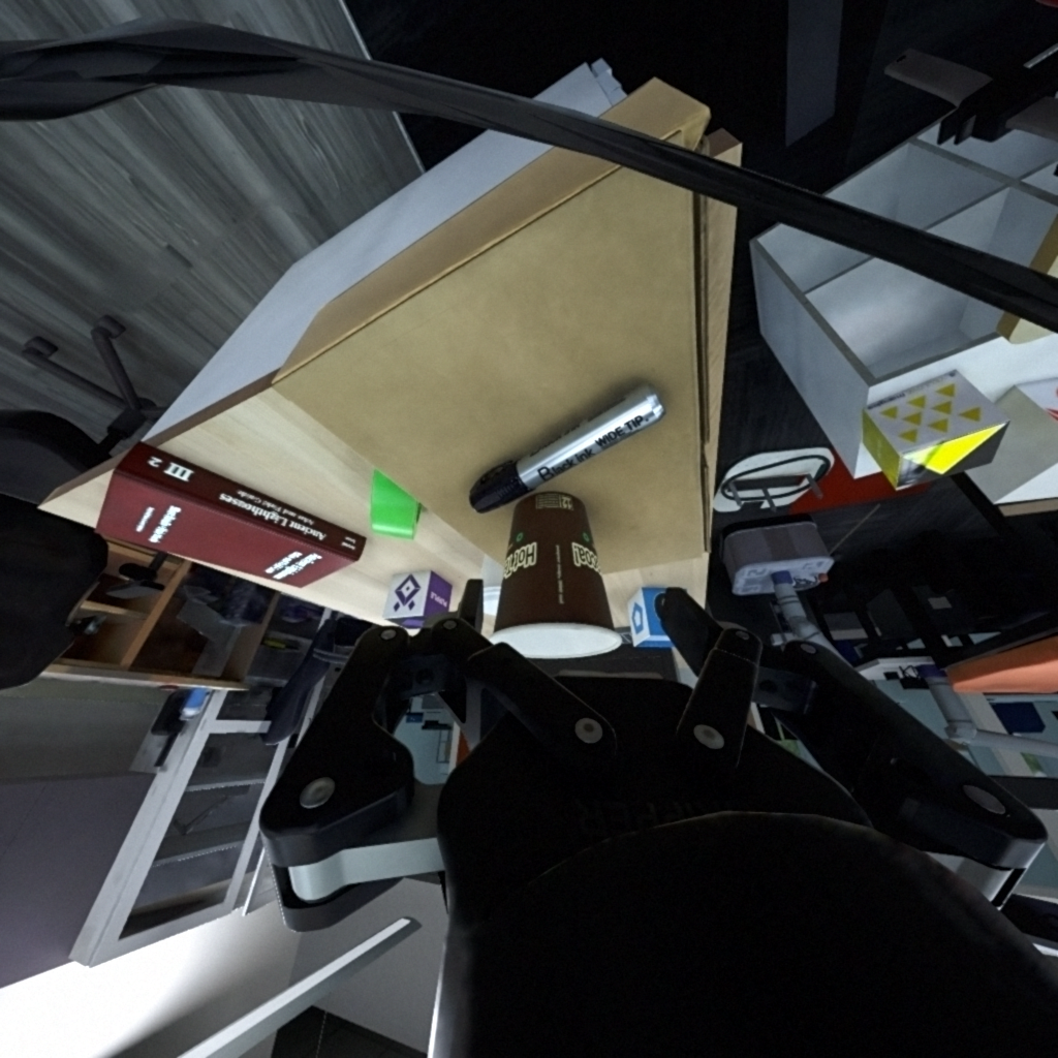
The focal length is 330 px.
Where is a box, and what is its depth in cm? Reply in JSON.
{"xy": [924, 425], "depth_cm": 52.7}
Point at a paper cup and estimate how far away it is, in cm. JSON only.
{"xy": [570, 584], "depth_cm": 20.5}
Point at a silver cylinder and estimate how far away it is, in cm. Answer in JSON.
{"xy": [622, 425], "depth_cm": 17.4}
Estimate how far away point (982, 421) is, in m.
0.49
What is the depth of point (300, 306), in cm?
53.9
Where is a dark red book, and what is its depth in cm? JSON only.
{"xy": [239, 526], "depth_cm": 39.5}
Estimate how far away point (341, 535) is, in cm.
45.9
